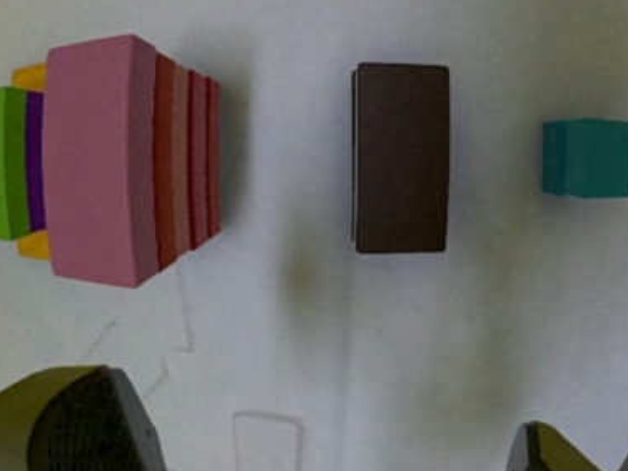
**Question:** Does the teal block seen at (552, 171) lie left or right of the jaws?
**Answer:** Right, that's it.

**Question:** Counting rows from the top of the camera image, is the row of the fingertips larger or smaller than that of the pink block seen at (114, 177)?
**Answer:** The row number is larger for the fingertips.

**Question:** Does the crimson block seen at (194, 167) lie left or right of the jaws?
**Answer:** Left, that's it.

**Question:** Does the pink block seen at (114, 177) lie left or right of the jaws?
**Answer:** Left, that's it.

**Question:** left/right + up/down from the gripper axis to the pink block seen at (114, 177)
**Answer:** Move the gripper 5.0 cm to the left and 5.7 cm up.

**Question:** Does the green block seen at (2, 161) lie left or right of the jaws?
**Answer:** Left, that's it.

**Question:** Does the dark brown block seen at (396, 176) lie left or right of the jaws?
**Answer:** Right, that's it.

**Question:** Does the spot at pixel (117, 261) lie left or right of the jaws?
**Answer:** Left, that's it.

